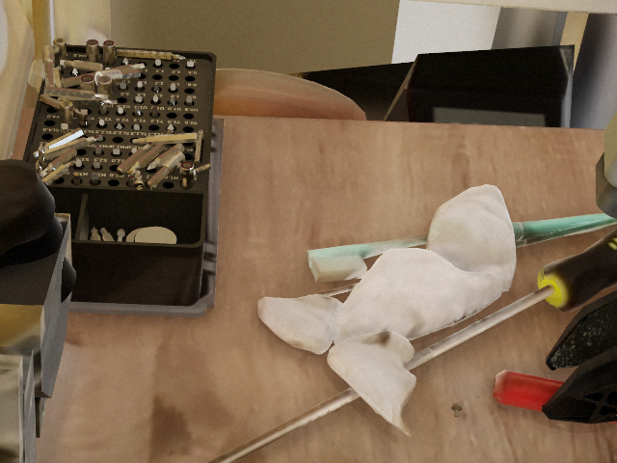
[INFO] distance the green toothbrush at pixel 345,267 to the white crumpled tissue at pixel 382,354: 7.6 centimetres.
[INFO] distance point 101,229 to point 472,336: 17.8 centimetres.
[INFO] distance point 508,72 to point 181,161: 29.9 centimetres.
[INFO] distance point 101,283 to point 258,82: 29.8 centimetres.
